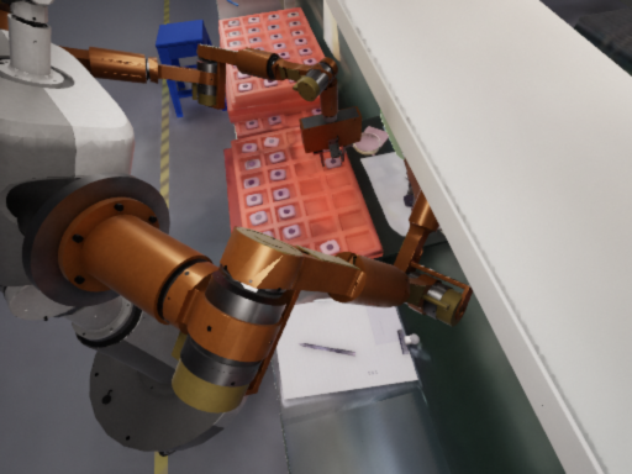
How far does the spot at pixel [225, 340] lie from the point of view of this shot?
1: 62.7 centimeters 2: 30.1 centimeters 3: 14.5 centimeters 4: 7.0 centimeters
2
How much farther from the camera is the spot at pixel [101, 128] than the spot at pixel [225, 267]?
1: 4.4 centimeters 2: 9.4 centimeters
2
Please report the distance between the lens and the clipboard at [310, 374].
1: 76.3 centimeters 2: 108.5 centimeters 3: 154.2 centimeters 4: 53.7 centimeters
1
Distance of the red work tray at [326, 204] from the lens?
1: 48.5 centimeters 2: 94.4 centimeters
2
Using depth, how far is the spot at pixel [401, 173] from the clipboard at [310, 374]?
1: 136.4 centimeters 2: 91.2 centimeters 3: 61.0 centimeters 4: 204.1 centimeters
3
